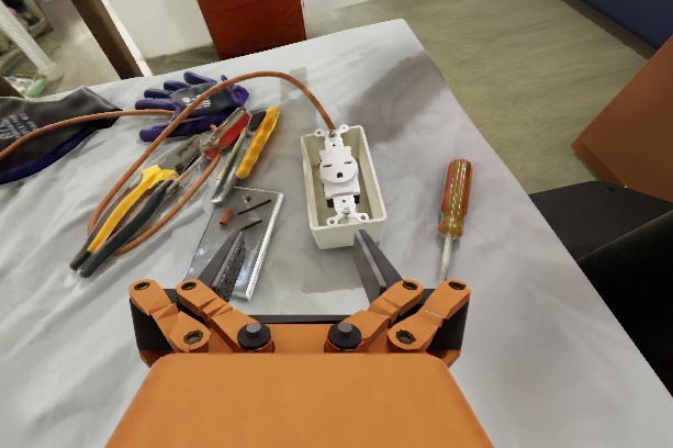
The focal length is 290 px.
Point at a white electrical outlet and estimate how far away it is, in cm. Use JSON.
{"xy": [337, 186], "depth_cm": 24.1}
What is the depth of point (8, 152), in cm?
40.6
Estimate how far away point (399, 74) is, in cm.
38.0
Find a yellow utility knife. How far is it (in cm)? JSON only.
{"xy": [242, 166], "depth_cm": 32.2}
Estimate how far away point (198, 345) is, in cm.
8.7
